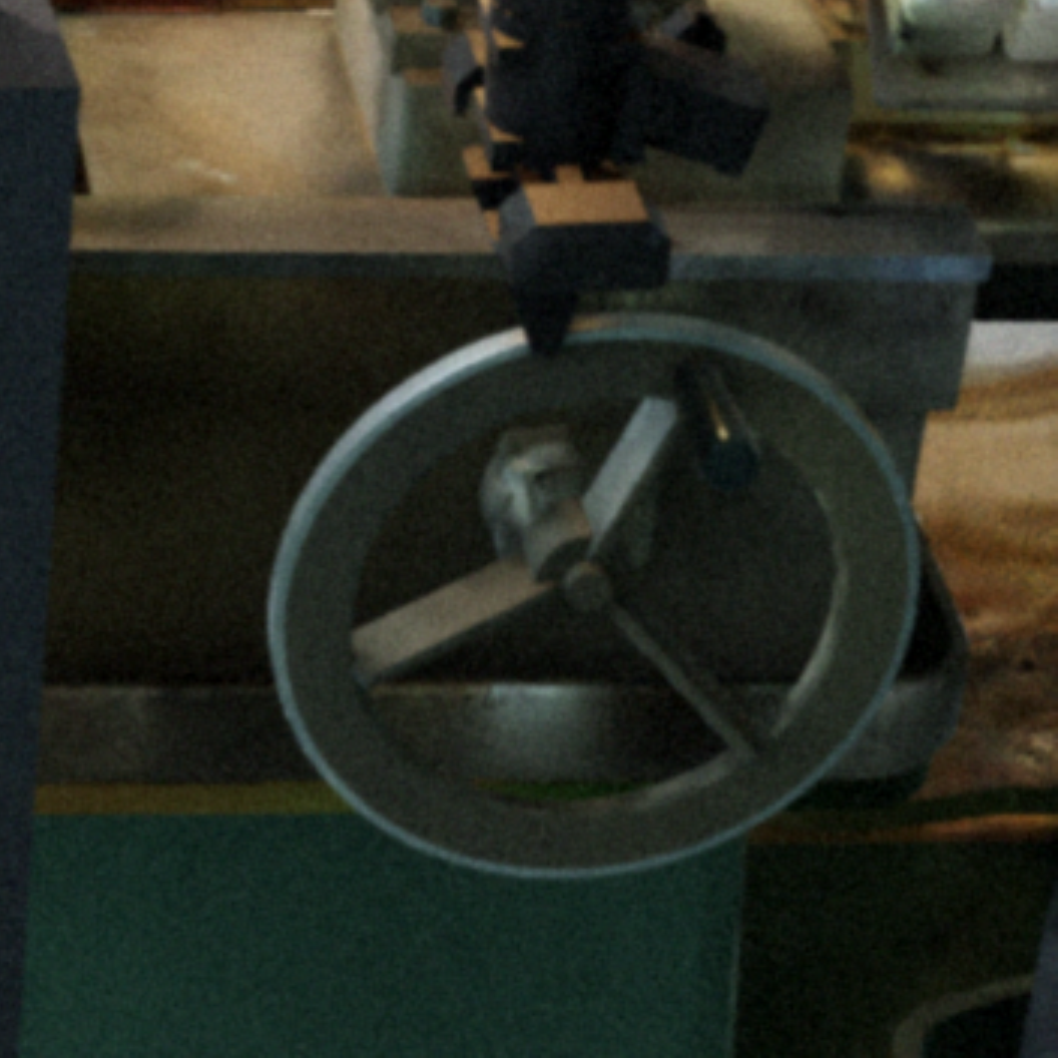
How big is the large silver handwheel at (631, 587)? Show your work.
True size ≈ 27.7 cm
Edges: (270, 660), (916, 531)
Apparent size = sqrt((916 - 270)^2 + (660 - 531)^2) = 659 px
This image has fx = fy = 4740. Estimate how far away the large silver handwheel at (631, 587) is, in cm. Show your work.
Distance from the camera = focal length * true size / apparent size = 4740 * 27.7 / 659 = 199.2 cm
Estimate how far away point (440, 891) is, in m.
2.210
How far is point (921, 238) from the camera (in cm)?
204.6
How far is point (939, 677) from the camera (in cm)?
212.8
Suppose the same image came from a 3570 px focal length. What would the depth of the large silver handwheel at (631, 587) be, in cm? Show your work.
Distance from the camera = focal length * true size / apparent size = 3570 * 27.7 / 659 = 150.1 cm
